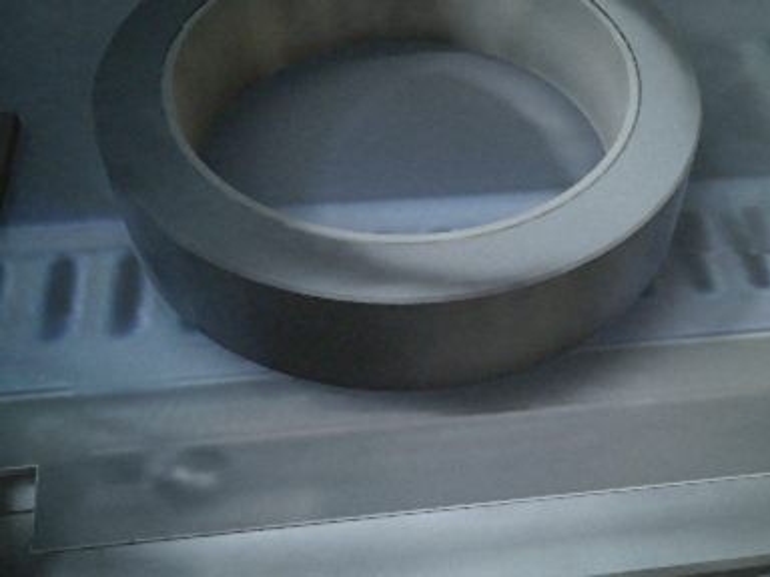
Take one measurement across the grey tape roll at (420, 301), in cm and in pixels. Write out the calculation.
Real size ≈ 8.7 cm
Edge pixels: (114, 195), (683, 195)
Apparent size = 683 − 114 = 569 px
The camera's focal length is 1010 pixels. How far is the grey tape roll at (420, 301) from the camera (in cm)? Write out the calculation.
Depth = focal length × real size / apparent size = 1010 × 8.7 / 569 = 15.4 cm
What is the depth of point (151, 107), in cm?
16.4
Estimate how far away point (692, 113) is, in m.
0.172
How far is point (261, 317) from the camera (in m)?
0.149
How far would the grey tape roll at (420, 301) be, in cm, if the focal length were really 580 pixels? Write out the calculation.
Depth = focal length × real size / apparent size = 580 × 8.7 / 569 = 8.9 cm
